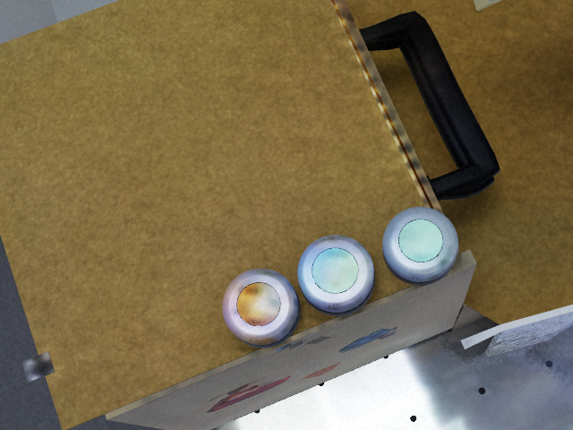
Query: What depth does the camera see the black handle at (x=459, y=133) at?
Options: 51.4 centimetres | 94.2 centimetres
Result: 94.2 centimetres
Query: Camera distance of the spot at pixel (x=269, y=111)?
Options: 23.6 centimetres | 46.6 centimetres | 91.9 centimetres
Result: 91.9 centimetres
Query: does the spot at pixel (x=4, y=227) exceed 51 centimetres in distance from the camera
Options: Yes | No
Result: Yes
Query: What depth would a depth sensor at the camera report for the blue light button at (x=354, y=293)?
Options: 43.9 centimetres | 12.7 centimetres | 23.6 centimetres | 81.7 centimetres
Result: 81.7 centimetres
